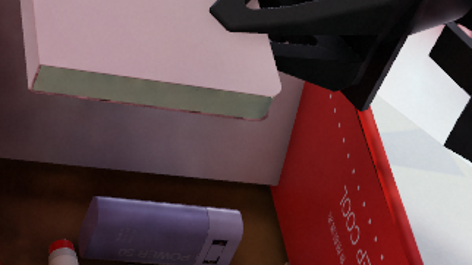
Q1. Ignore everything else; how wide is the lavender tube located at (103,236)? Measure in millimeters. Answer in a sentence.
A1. I'd put it at 35 mm.

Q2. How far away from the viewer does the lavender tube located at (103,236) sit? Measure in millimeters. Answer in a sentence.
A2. I'd say 789 mm.

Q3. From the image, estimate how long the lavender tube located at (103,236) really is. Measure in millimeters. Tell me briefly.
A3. Around 88 mm, longest side.

